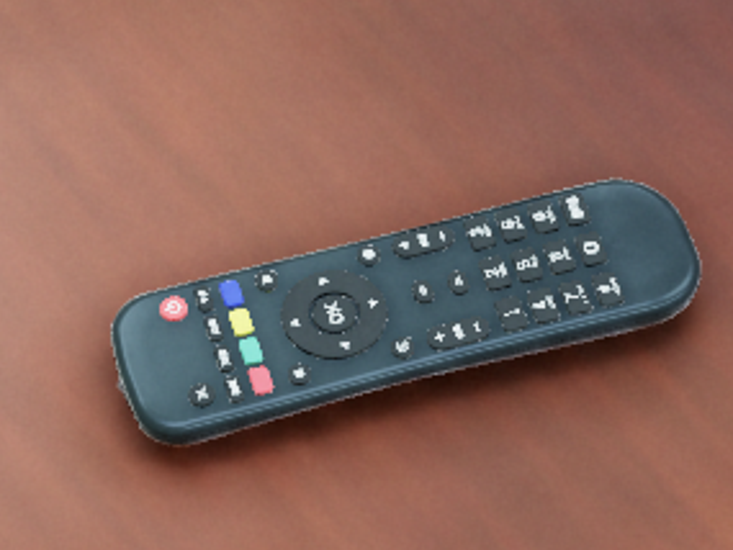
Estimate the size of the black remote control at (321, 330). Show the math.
Physical size ≈ 14.7 cm
Edge pixels: (118, 381), (691, 238)
Size in the image = √((691 - 118)² + (381 - 238)²) = 591 px
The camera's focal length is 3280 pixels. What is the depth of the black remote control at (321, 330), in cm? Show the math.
Depth = focal length × physical size / size in the image = 3280 × 14.7 / 591 = 81.6 cm
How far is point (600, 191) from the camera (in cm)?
83.2
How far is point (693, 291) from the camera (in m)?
0.822
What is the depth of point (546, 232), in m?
0.822
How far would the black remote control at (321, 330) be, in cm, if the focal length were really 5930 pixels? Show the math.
Depth = focal length × physical size / size in the image = 5930 × 14.7 / 591 = 147.5 cm
